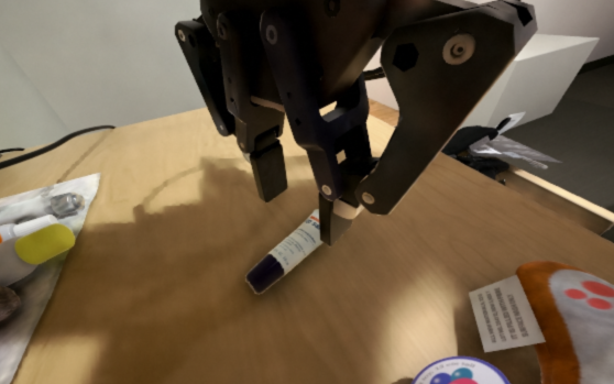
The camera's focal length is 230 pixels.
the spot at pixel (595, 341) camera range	88 mm
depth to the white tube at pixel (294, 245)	162 mm
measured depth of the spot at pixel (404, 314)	143 mm
